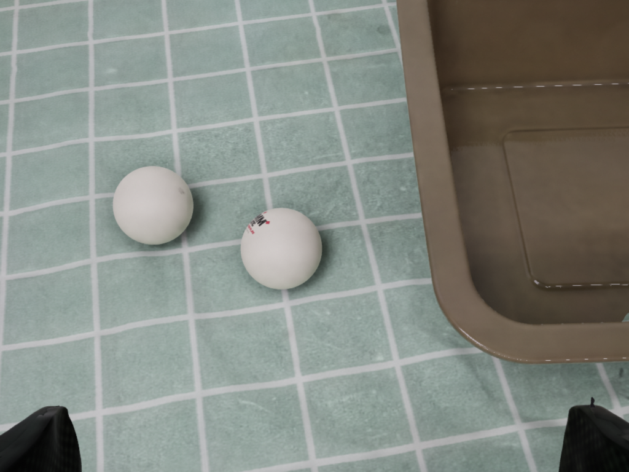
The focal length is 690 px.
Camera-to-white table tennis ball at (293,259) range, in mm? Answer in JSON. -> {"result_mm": 324}
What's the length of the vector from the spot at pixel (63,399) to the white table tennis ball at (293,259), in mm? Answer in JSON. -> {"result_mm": 127}
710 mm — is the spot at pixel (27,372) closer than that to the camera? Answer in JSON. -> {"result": true}
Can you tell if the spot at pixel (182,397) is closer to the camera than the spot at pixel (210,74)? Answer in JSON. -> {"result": true}
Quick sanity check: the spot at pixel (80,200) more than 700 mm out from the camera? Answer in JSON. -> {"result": false}
